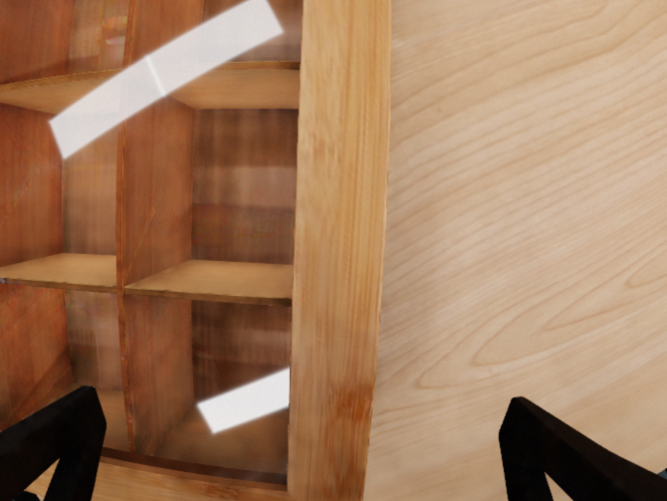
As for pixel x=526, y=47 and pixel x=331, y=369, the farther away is pixel x=526, y=47.
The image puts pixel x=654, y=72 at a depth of 192 millimetres.
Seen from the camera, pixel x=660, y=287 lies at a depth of 204 millimetres.
